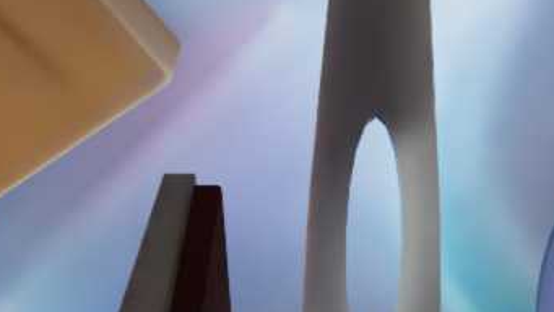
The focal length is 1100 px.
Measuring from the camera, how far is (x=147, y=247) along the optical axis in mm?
113

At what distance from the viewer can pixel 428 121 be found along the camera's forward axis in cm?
13.4

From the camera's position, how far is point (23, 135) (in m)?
0.295

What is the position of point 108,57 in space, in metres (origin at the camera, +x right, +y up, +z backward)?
(-0.043, 0.025, -0.282)

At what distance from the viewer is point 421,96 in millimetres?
135

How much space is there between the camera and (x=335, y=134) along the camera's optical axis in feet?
0.436

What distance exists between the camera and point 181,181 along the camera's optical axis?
4.81 inches

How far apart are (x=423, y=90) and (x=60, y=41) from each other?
0.163 meters

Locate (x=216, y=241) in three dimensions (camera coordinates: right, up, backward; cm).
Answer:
(-0.6, -0.9, -11.9)

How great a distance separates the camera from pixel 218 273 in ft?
0.395

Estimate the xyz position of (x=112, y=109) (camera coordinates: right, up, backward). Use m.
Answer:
(-0.042, 0.012, -0.289)

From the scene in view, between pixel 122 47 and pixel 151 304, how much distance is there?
7.11 inches

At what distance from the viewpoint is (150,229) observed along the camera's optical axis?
0.379 feet

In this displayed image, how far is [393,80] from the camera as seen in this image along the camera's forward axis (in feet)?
0.445
